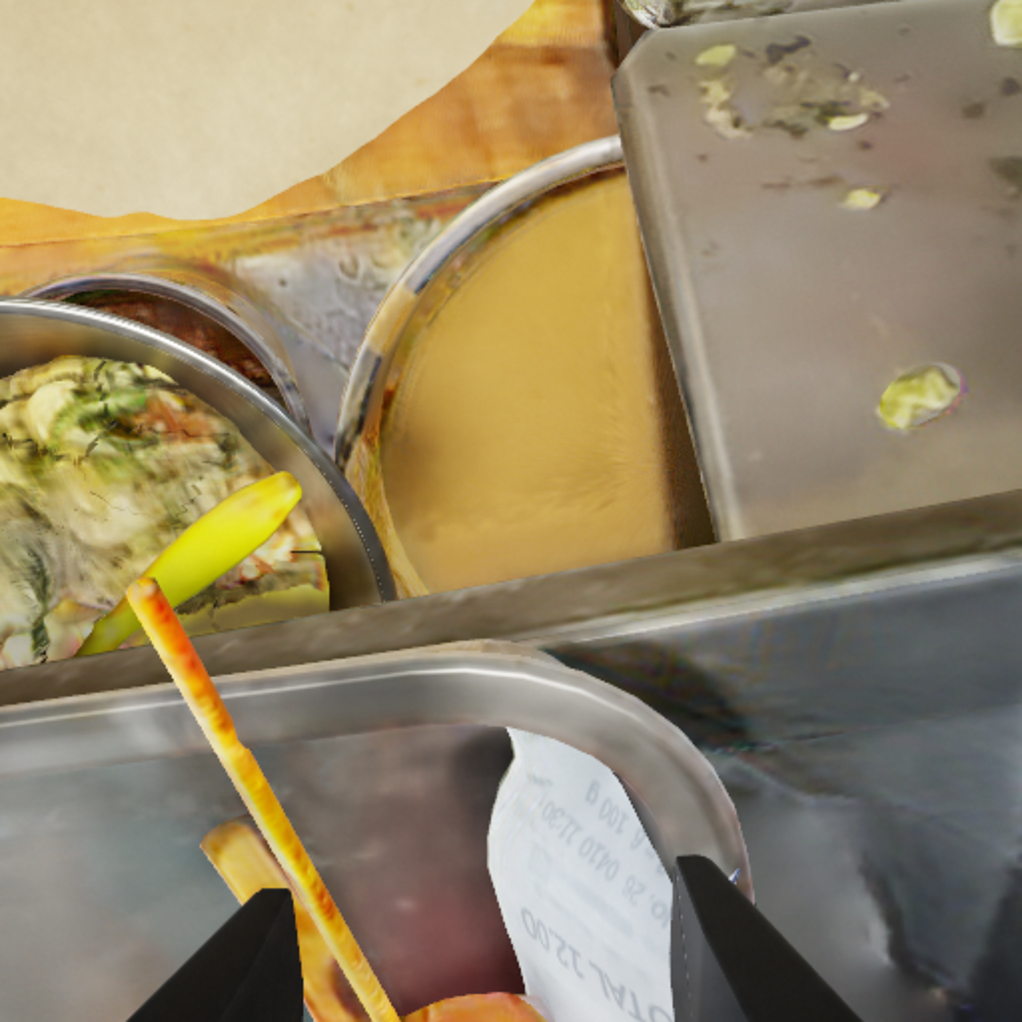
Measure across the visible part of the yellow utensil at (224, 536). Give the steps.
Real size: about 2.5 cm
Opposite edges: (205, 513), (243, 560)
Size in pixels = sqrt((243 - 205)^2 + (560 - 513)^2) = 60 px
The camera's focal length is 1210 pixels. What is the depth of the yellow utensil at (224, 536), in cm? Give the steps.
Distance = focal length * real size / size in pixels = 1210 * 2.5 / 60 = 50.4 cm
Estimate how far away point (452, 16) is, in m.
0.517
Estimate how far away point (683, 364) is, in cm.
35.7
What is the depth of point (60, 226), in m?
0.555
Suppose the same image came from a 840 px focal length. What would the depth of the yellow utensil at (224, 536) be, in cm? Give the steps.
Distance = focal length * real size / size in pixels = 840 * 2.5 / 60 = 35.0 cm
